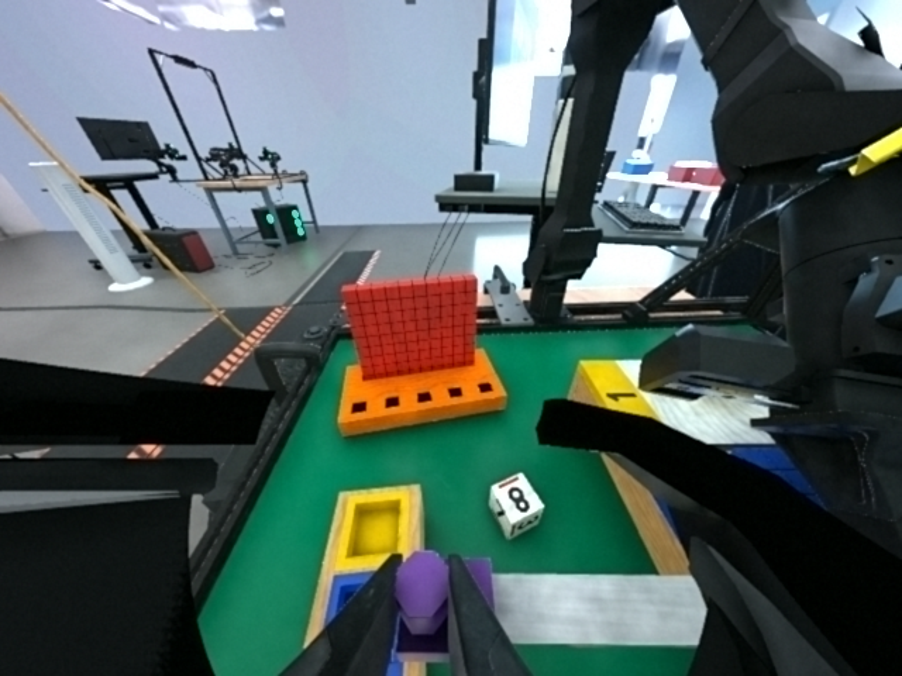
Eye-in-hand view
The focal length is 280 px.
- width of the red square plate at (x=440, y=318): 139 millimetres
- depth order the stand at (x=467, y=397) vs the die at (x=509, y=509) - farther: the stand
